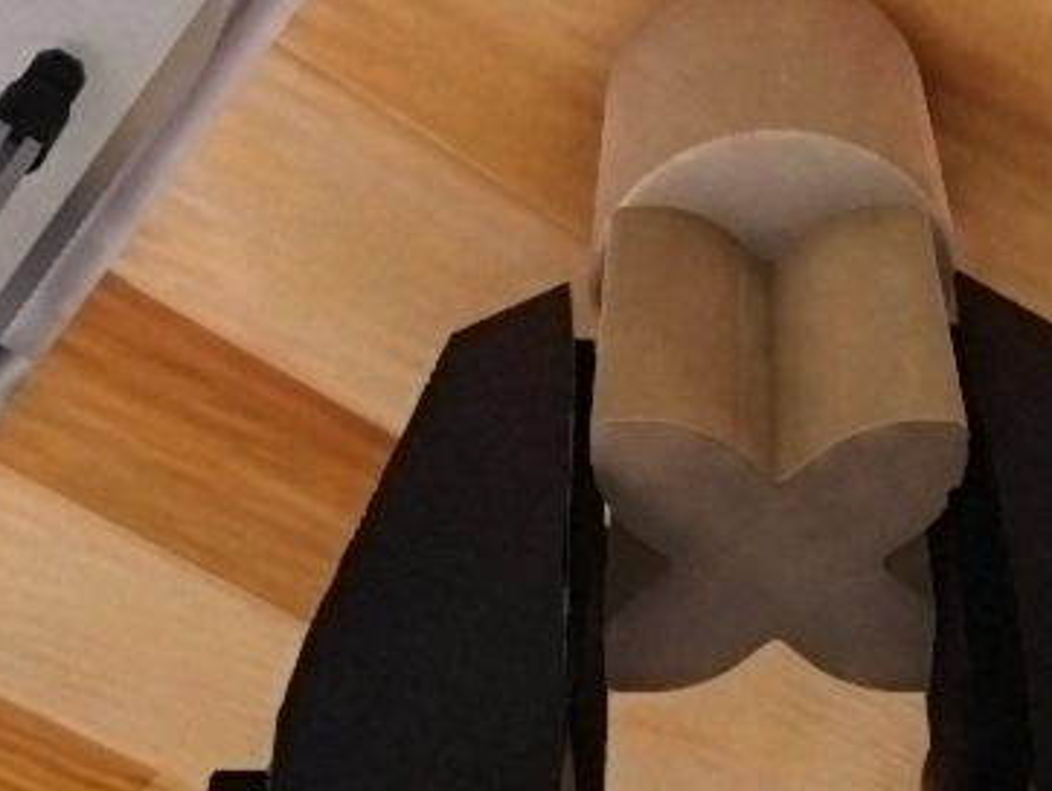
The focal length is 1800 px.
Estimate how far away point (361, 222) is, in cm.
17.1
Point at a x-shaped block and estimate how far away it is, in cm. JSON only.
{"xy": [800, 376], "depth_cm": 12.2}
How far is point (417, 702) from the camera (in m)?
0.099
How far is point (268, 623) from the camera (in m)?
0.198
